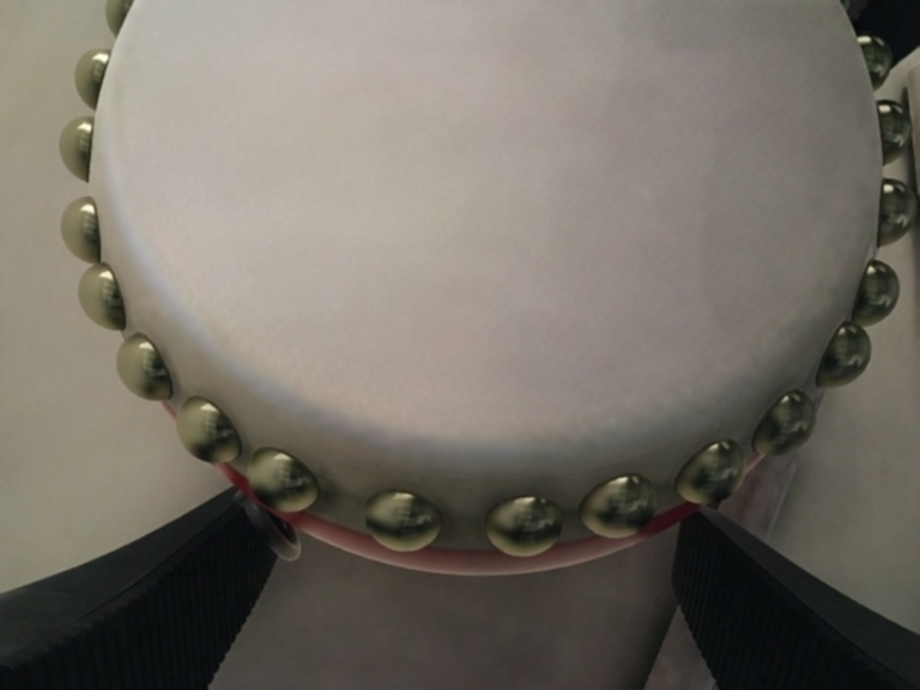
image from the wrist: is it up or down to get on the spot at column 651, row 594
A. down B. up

A. down

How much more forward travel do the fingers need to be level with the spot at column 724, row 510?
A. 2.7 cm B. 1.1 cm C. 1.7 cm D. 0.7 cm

A. 2.7 cm

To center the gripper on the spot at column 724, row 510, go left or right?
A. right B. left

A. right

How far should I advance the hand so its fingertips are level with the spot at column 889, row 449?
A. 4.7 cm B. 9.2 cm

A. 4.7 cm

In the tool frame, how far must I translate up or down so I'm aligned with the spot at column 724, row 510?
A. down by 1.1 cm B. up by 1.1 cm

A. down by 1.1 cm

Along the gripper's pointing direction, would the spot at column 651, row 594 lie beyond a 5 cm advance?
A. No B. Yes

A. No

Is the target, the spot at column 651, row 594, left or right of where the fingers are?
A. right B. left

A. right

